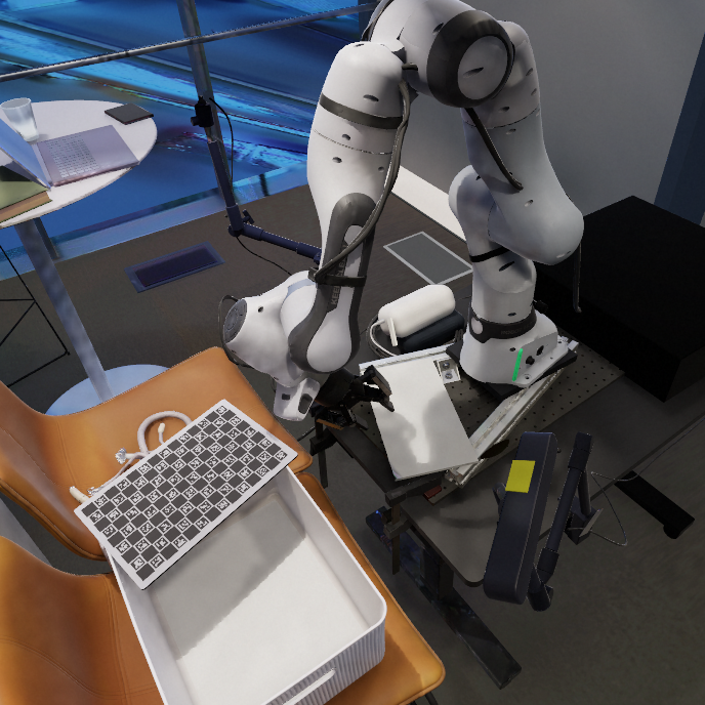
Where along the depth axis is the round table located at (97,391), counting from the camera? 2.18 meters.
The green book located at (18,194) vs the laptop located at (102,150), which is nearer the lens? The green book.
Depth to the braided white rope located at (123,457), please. 1.20 meters.
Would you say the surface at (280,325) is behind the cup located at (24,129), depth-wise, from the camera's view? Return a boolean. False
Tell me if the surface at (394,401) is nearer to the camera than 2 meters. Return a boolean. True
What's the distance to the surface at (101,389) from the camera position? 2.17 meters.
